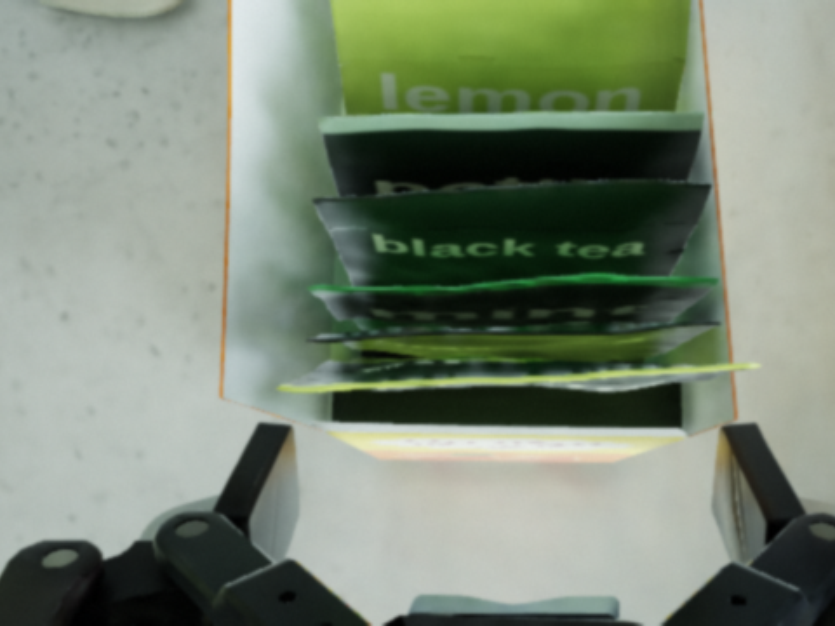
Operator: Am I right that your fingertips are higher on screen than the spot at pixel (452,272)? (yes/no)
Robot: No.
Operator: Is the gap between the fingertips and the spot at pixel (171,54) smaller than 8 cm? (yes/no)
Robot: No
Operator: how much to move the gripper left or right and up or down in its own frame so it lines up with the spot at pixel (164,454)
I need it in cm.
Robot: It's 9.6 cm to the left and 3.7 cm down.
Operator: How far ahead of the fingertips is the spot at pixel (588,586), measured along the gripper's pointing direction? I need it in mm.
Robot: Around 41 mm forward.
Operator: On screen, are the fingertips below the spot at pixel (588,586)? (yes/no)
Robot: No.
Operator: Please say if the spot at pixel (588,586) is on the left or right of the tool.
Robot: Looks like right.
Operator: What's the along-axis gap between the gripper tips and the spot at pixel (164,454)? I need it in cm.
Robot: Looks like 5.8 cm.
